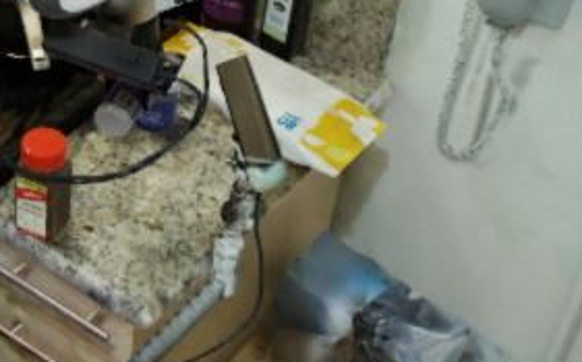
Which is the closer of the two, the purple spice bottle near x=131, y=102 or the shiny blue-grey package near x=326, y=294?
The purple spice bottle is closer to the camera.
Verify: pixel x=183, y=201 has smaller depth from the camera than pixel x=462, y=346. Yes or no?
yes
how far between the purple spice bottle near x=131, y=102 and the shiny blue-grey package near x=326, y=294
It's about 0.55 meters.
From the camera, how far is pixel x=77, y=29?
Its depth is about 1.44 meters.
Give me the range from the camera to pixel x=454, y=121.
Looks like 1.99 meters.
Compare the depth of pixel x=67, y=309 and pixel x=558, y=352; which is closer to the camera?
Pretty sure it's pixel x=67, y=309.
